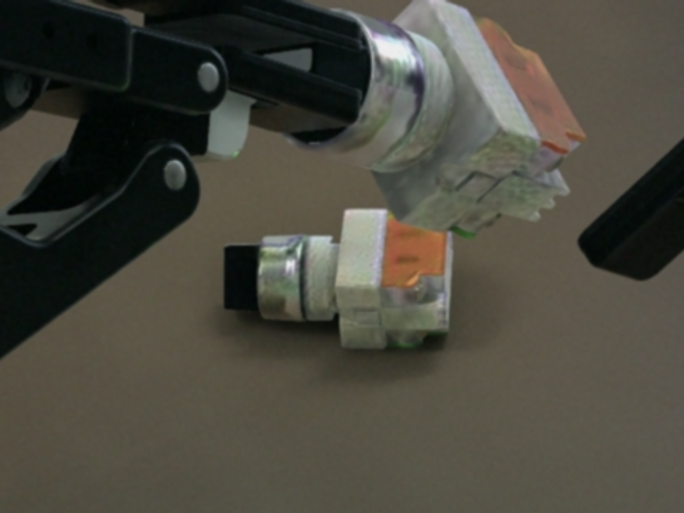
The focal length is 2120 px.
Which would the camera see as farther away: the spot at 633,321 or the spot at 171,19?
The spot at 633,321
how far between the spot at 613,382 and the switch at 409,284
2.9in
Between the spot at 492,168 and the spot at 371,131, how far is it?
1.2in
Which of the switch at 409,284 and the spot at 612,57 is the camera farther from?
The spot at 612,57
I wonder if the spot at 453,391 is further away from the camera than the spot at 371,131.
Yes
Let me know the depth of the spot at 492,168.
16.3in
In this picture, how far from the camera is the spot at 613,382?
27.0in
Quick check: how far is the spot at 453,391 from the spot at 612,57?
7.1in
